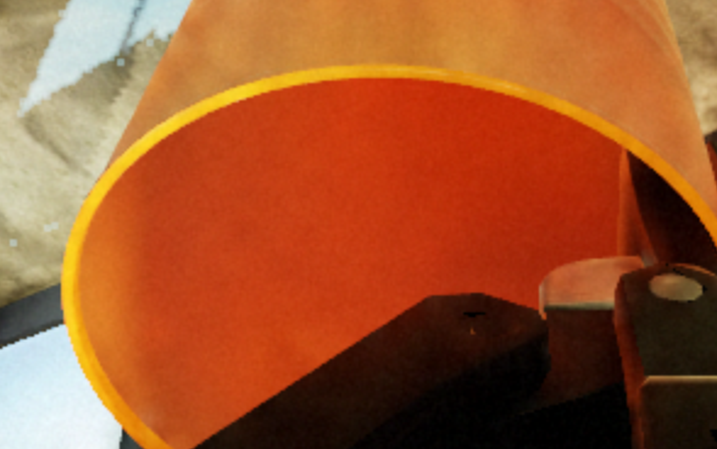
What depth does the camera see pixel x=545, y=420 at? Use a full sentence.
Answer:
Seen from the camera, pixel x=545, y=420 lies at a depth of 118 mm.
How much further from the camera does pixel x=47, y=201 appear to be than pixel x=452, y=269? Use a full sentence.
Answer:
Subtracting the depth of pixel x=452, y=269 from that of pixel x=47, y=201 gives 413 mm.
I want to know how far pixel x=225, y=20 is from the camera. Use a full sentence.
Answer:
By my estimate, pixel x=225, y=20 is 146 mm from the camera.
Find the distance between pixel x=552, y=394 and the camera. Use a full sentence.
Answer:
The camera sees pixel x=552, y=394 at a depth of 119 mm.
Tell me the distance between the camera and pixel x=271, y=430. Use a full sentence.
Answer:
From where the picture was taken, pixel x=271, y=430 is about 107 mm away.
